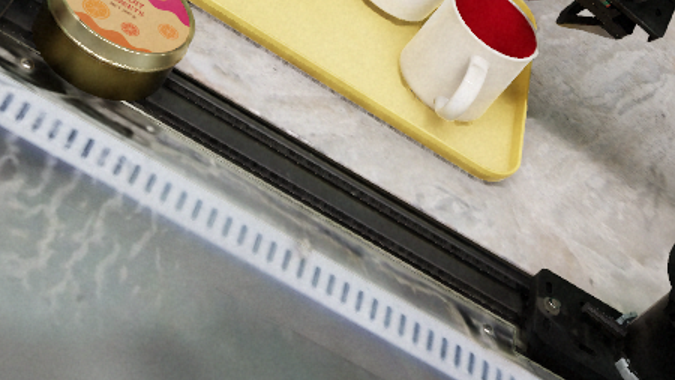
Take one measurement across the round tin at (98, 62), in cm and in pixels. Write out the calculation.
Actual span ~ 8.8 cm
Endpoints: (31, 24), (152, 92)
Span in the image = sqrt((152 - 31)**2 + (92 - 24)**2) = 139 px
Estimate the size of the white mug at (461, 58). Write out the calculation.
Actual span ~ 11.4 cm
Endpoints: (421, 102), (513, 1)
Span in the image = sqrt((513 - 421)**2 + (102 - 1)**2) = 137 px
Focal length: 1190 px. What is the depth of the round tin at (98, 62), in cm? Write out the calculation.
Depth = focal length * actual span / span in the image = 1190 * 8.8 / 139 = 75.3 cm
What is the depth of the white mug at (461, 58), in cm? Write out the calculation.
Depth = focal length * actual span / span in the image = 1190 * 11.4 / 137 = 99.0 cm
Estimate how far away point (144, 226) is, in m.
0.711
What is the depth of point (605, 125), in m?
1.087
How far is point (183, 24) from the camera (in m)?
0.785
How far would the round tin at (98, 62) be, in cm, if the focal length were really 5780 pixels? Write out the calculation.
Depth = focal length * actual span / span in the image = 5780 * 8.8 / 139 = 365.9 cm
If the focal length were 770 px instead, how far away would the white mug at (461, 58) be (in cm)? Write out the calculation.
Depth = focal length * actual span / span in the image = 770 * 11.4 / 137 = 64.1 cm
